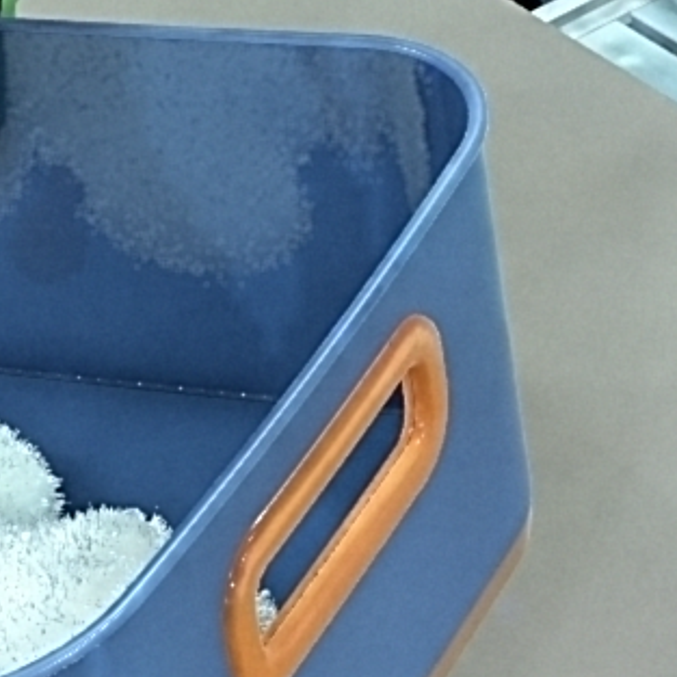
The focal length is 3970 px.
Please determine how far apart pixel [332, 489] and pixel [565, 643] are. Use cm.
Best guess: 17.6 centimeters.
Distance from camera to pixel [332, 489]: does it exceed 110 centimeters? (yes/no)
no
Depth estimate for pixel [652, 236], please. Use cm.
It's roughly 107.4 centimeters from the lens.
